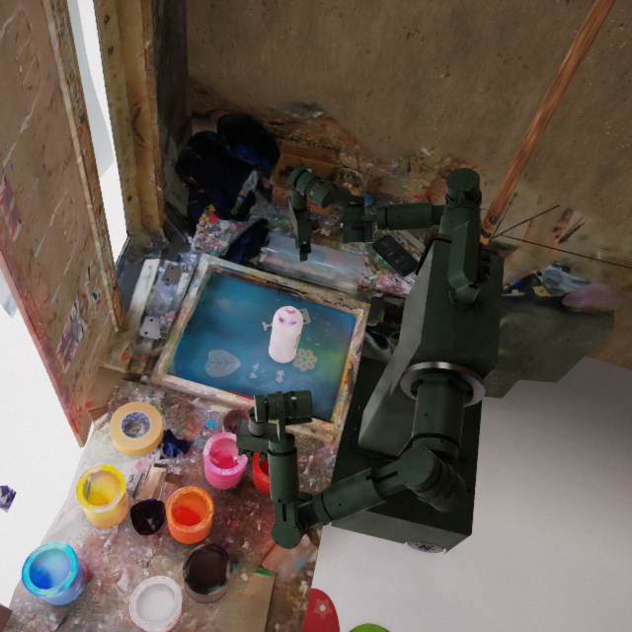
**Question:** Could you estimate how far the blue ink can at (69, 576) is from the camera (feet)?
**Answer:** 5.0

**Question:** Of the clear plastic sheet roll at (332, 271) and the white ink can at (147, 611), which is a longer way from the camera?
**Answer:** clear plastic sheet roll

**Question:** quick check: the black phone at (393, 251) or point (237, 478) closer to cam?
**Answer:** point (237, 478)

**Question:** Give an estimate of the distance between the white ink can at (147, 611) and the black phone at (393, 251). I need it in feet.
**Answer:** 4.4

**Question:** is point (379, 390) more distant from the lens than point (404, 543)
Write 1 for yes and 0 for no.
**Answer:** 0

